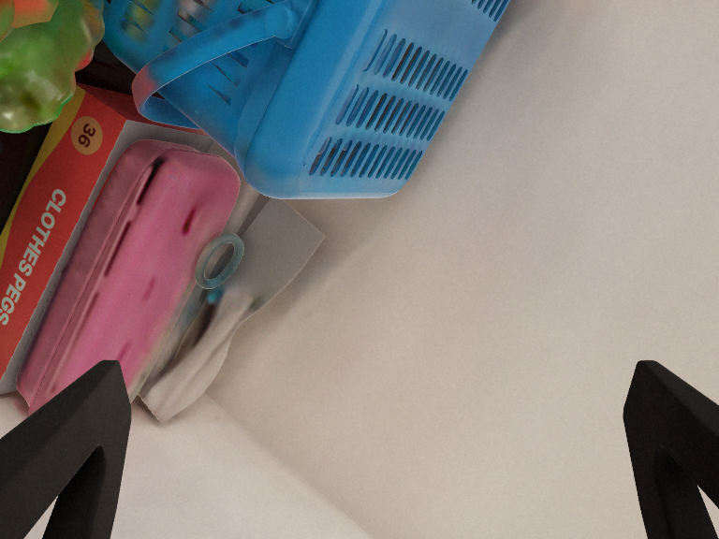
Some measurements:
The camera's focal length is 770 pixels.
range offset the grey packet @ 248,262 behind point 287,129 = 6.3 inches.
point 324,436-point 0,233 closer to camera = Point 0,233.
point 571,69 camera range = 16.5 inches.
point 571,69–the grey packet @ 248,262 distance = 8.6 inches.
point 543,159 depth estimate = 17.0 inches.
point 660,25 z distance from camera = 15.7 inches.
